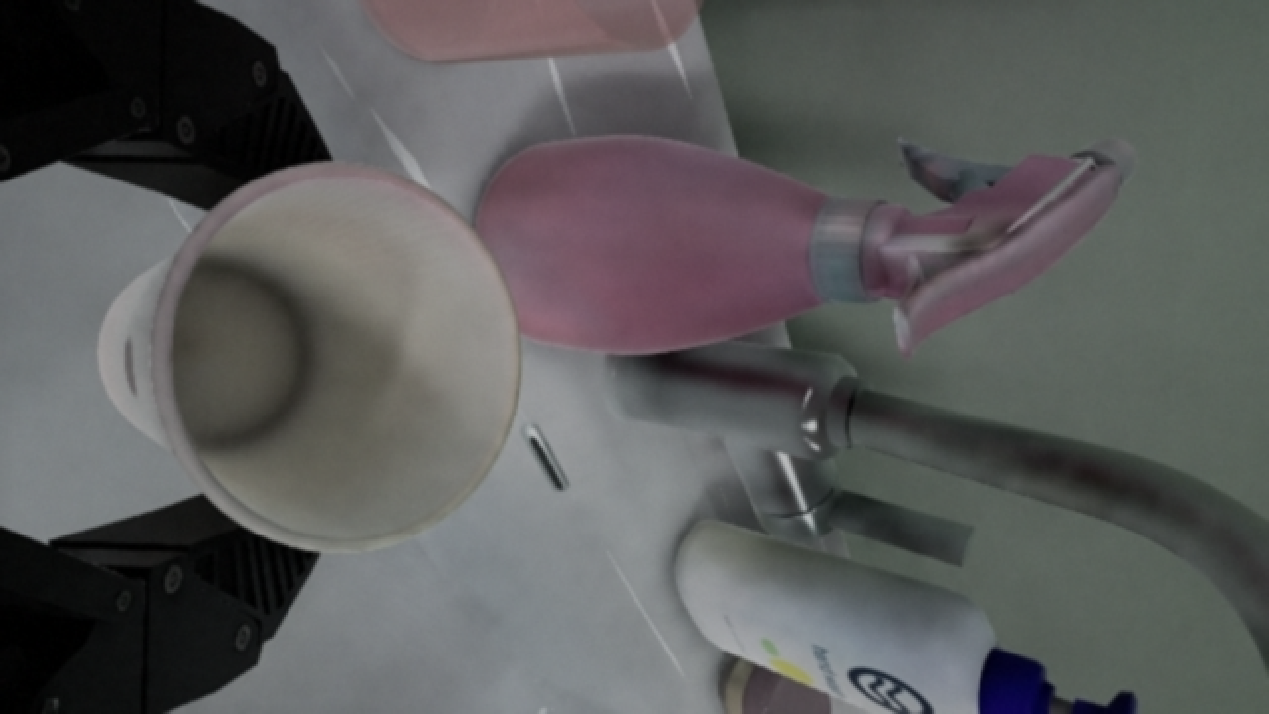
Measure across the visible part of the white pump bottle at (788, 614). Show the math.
Real span ≈ 15.1 cm
Edge pixels: (676, 581), (981, 671)
Span in the image = sqrt((981 - 676)^2 + (671 - 581)^2) = 318 px
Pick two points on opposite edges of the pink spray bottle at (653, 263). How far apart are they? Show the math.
Real span ≈ 7.4 cm
Edge pixels: (653, 137), (653, 352)
Span in the image = 352 - 137 = 215 px
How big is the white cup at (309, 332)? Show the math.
Real span ≈ 7.4 cm
Edge pixels: (199, 222), (470, 493)
Span in the image = sqrt((470 - 199)^2 + (493 - 222)^2) = 383 px
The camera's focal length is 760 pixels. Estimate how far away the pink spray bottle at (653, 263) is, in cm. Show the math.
Distance = focal length * real span / span in the image = 760 * 7.4 / 215 = 26.2 cm
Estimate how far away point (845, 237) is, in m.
0.214
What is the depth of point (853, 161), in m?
0.429
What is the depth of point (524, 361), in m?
0.322
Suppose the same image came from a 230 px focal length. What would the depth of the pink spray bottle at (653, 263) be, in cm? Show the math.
Distance = focal length * real span / span in the image = 230 * 7.4 / 215 = 7.9 cm
